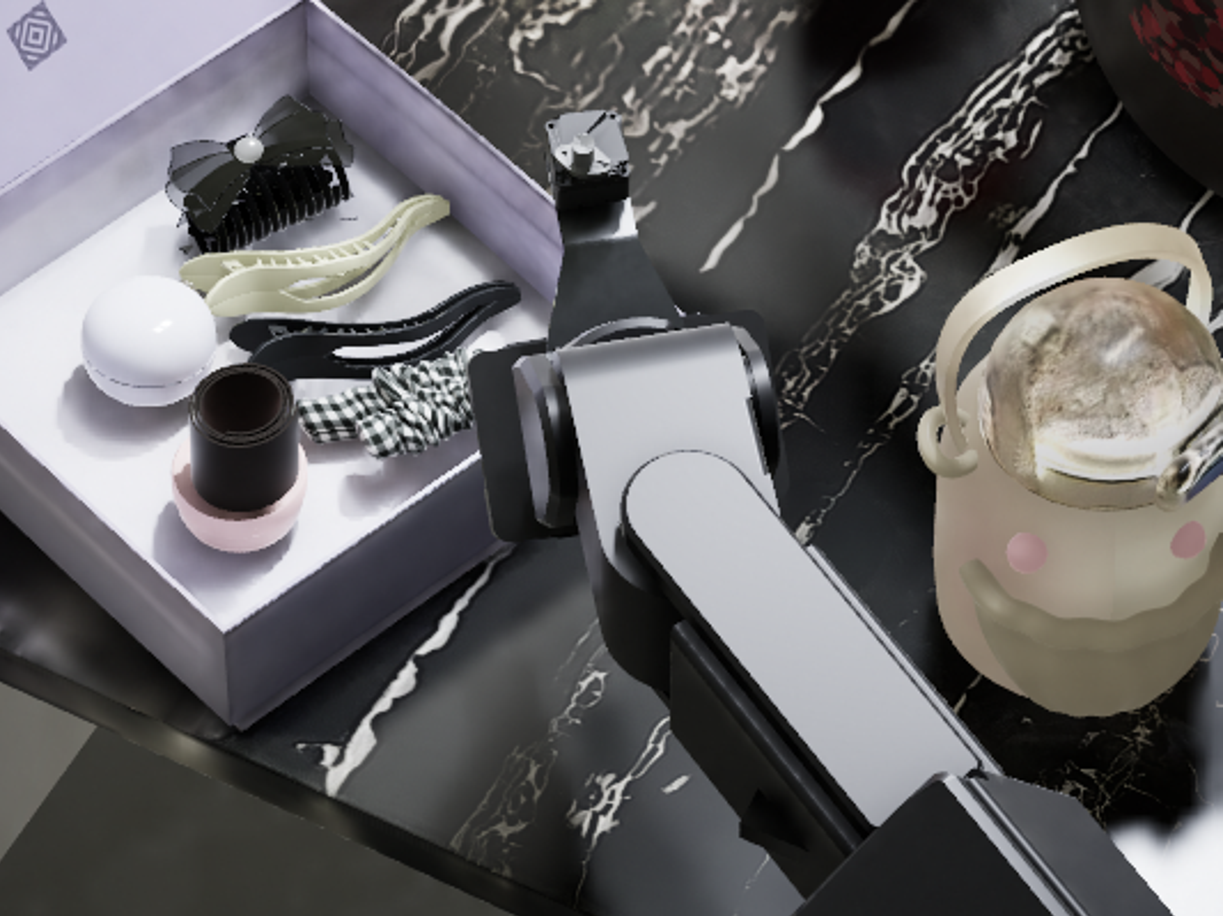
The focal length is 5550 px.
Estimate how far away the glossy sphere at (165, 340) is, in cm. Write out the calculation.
Real size ≈ 5.1 cm
Edge pixels: (80, 340), (215, 340)
Apparent size = 215 - 80 = 135 px
Depth = focal length * real size / apparent size = 5550 * 5.1 / 135 = 209.7 cm
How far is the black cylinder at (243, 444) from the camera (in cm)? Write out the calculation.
Real size ≈ 5.5 cm
Edge pixels: (240, 363), (247, 511)
Apparent size = sqrt((247 - 240)^2 + (511 - 363)^2) = 148 px
Depth = focal length * real size / apparent size = 5550 * 5.5 / 148 = 206.2 cm
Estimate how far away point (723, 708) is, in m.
1.705
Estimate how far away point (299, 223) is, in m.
2.184
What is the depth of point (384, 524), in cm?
202.2
